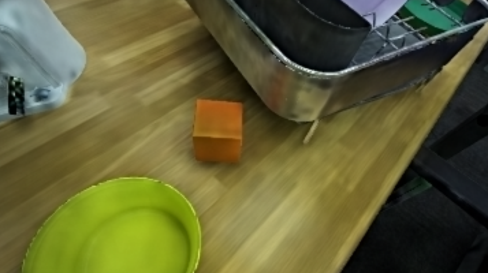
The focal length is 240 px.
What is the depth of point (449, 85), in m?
0.435
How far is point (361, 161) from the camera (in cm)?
32.4
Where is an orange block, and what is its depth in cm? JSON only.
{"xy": [223, 122], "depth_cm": 25.9}
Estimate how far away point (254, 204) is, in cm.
27.4
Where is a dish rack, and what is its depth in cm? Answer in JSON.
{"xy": [402, 66], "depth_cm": 27.5}
